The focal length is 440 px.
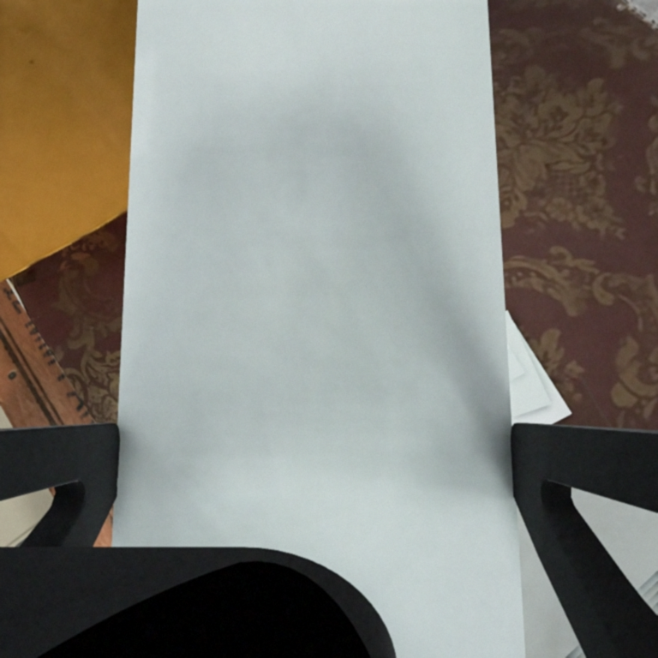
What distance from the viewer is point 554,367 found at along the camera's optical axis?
1.261 feet

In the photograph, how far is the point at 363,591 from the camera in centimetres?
9.1

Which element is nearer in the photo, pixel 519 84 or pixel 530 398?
pixel 530 398

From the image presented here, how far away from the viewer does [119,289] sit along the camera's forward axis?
413 millimetres

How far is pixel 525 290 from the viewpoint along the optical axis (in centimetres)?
40.5

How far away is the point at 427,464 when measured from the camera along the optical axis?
9.4 cm

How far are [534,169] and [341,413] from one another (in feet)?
1.434

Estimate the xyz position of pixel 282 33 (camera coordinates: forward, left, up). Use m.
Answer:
(0.107, 0.011, 0.072)

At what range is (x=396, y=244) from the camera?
0.100 m

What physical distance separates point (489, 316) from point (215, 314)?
62mm

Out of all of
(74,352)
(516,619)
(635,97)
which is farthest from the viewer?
(635,97)

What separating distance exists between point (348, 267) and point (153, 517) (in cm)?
6.9

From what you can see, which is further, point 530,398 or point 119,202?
point 530,398

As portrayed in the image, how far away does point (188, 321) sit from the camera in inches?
3.86

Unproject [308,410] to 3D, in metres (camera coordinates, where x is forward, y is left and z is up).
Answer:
(0.096, 0.004, -0.018)

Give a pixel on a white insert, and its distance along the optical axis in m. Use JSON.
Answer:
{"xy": [556, 412], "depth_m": 0.365}

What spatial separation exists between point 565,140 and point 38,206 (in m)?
0.473

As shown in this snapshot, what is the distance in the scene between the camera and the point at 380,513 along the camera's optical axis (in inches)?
3.67
